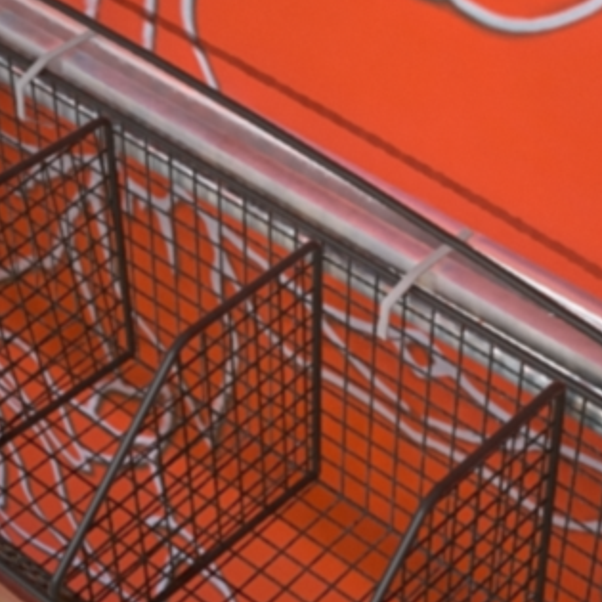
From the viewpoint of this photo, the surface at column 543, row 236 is 604 millimetres away.
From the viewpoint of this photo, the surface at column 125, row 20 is 707 millimetres away.
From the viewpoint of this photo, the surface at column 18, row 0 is 736 millimetres away.
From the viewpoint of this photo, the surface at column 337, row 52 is 628 millimetres away.
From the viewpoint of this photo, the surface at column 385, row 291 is 634 millimetres away.
